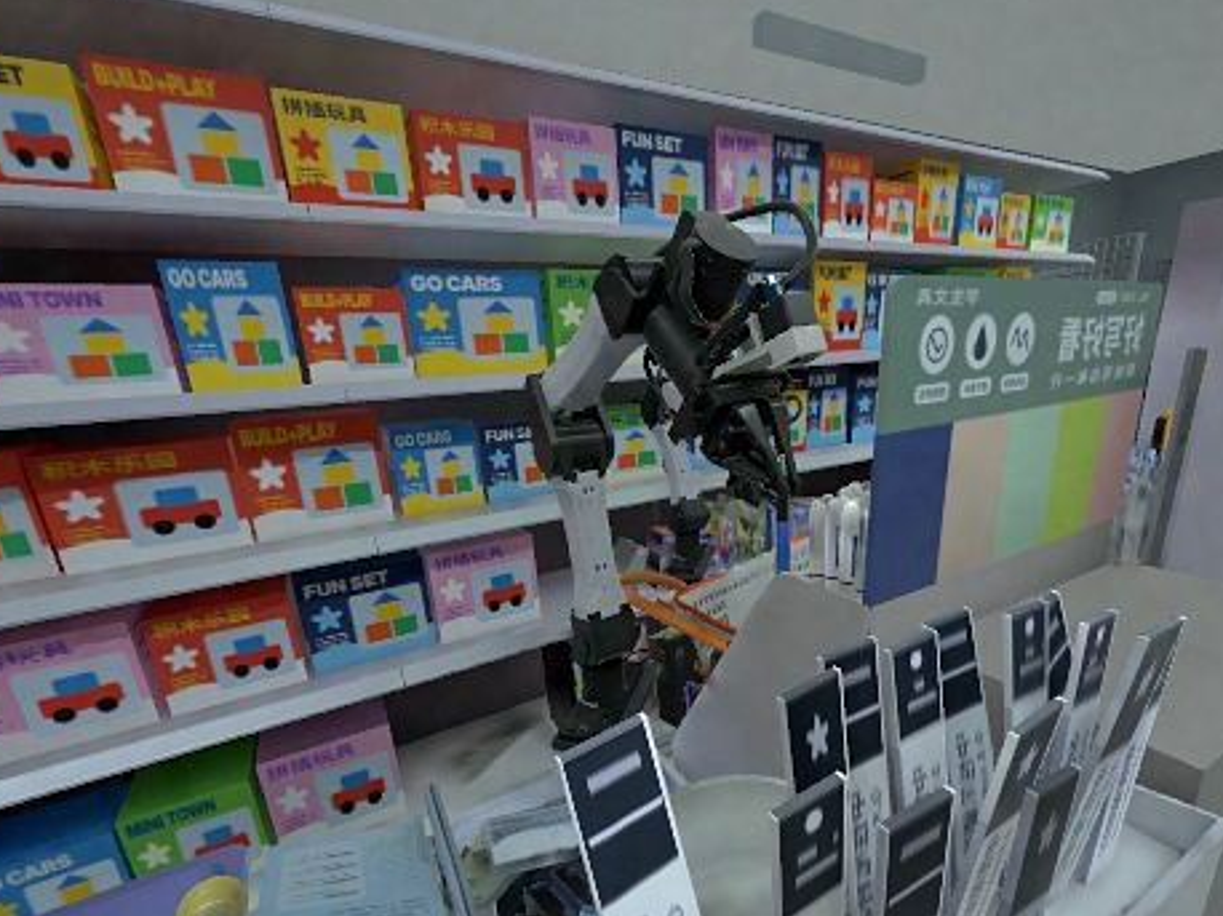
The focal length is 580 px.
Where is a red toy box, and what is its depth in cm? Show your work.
Location: (311, 474)
Endpoints: (300, 411), (322, 534)
Size in the image = √((322 - 300)² + (534 - 411)²) = 125 px
Real size ≈ 27.8 cm
Distance = focal length × real size / size in the image = 580 × 27.8 / 125 = 129.0 cm
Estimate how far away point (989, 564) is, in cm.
41.8
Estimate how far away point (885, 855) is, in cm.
12.8
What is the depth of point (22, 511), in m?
1.098
